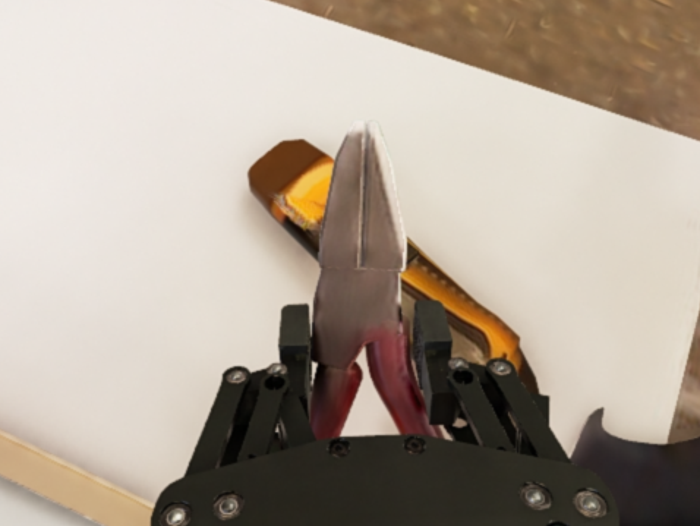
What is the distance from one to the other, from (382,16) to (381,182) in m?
0.18

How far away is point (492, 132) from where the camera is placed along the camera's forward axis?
0.31 meters

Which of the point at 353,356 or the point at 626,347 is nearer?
the point at 353,356

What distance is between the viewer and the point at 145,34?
0.30 m

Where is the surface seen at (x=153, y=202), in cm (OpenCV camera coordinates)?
(-8.6, -2.6, 27.3)

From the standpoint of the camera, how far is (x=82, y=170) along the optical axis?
272mm

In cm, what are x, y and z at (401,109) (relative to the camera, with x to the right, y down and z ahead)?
(2.5, -7.4, 30.7)

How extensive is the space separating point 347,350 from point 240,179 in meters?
0.13

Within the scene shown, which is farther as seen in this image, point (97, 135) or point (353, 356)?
point (97, 135)

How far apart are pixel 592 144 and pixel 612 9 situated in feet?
0.28

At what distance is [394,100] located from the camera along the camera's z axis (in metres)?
0.31

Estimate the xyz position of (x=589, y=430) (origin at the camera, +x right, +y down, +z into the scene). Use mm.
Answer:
(101, 71, 269)

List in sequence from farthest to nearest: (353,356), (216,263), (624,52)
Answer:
(624,52), (216,263), (353,356)

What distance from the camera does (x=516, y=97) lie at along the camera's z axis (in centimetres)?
32.0

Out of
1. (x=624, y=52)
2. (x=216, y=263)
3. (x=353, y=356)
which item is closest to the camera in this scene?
(x=353, y=356)

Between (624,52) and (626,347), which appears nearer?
(626,347)

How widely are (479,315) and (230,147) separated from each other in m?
0.13

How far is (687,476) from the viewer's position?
0.865 ft

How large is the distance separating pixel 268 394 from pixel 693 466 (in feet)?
0.68

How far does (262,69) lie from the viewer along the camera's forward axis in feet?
0.99

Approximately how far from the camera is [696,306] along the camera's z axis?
0.30m

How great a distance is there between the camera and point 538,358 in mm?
279

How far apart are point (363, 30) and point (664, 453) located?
23.9 centimetres
